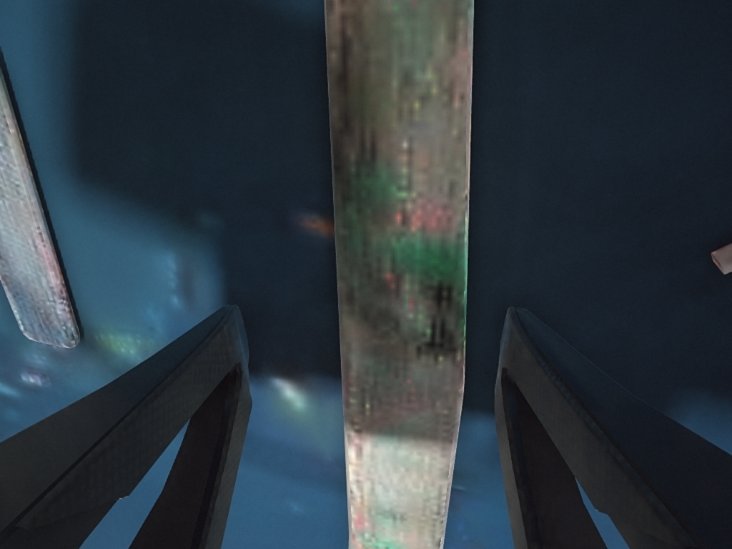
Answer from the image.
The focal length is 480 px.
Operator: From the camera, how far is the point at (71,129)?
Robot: Roughly 11.2cm.
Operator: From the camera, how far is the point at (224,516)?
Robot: Roughly 9.0cm.
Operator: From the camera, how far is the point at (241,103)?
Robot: Roughly 10.1cm.
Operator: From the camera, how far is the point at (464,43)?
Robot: Roughly 7.9cm.
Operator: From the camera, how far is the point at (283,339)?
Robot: Roughly 12.5cm.
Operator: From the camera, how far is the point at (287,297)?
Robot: Roughly 11.9cm.
